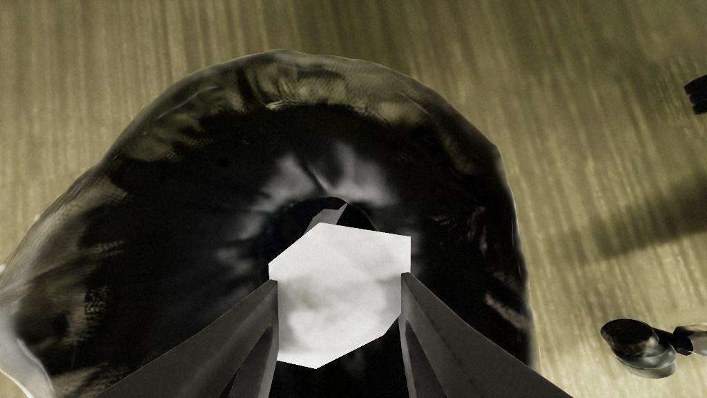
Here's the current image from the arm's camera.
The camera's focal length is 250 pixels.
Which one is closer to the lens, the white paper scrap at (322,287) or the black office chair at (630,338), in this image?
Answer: The white paper scrap sits closer.
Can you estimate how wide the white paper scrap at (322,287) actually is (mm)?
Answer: Close to 39 mm.
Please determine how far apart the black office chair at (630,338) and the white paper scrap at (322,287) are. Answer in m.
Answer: Estimated: 0.463 m.
